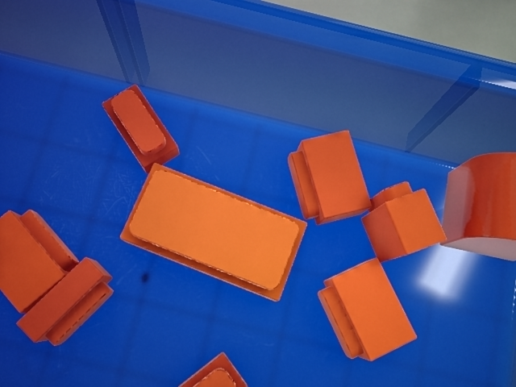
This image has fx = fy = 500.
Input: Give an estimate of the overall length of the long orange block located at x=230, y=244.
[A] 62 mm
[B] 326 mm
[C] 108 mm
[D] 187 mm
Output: A
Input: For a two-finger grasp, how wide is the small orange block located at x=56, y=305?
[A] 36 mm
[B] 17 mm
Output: B
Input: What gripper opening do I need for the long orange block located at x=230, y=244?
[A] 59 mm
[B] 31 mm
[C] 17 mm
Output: B
